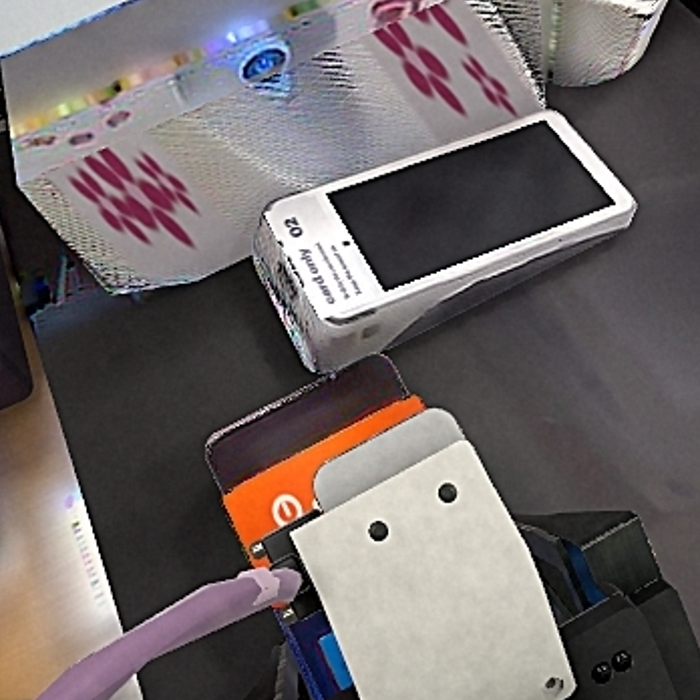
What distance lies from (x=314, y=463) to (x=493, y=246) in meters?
0.136

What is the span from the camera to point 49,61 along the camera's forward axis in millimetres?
310

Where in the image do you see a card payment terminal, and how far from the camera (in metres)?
(550,204), 0.406 metres

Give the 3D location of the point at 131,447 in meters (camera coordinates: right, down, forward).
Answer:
(-0.100, 0.044, 0.406)

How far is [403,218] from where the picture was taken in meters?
0.399

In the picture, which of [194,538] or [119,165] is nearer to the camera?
[119,165]

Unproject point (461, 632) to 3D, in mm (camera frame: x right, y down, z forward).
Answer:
(27, 69, 224)

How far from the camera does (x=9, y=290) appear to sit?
1.839 ft

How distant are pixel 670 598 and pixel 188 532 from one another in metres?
0.203

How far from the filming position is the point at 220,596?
0.167 m

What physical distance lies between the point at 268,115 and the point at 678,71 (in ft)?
0.844

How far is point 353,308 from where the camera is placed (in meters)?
0.373

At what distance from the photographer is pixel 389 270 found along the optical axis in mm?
384

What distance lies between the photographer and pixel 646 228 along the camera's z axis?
0.429 metres

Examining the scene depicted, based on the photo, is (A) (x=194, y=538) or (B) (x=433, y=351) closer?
(A) (x=194, y=538)

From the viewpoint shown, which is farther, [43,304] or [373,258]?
[43,304]

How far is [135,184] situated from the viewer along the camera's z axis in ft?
1.131
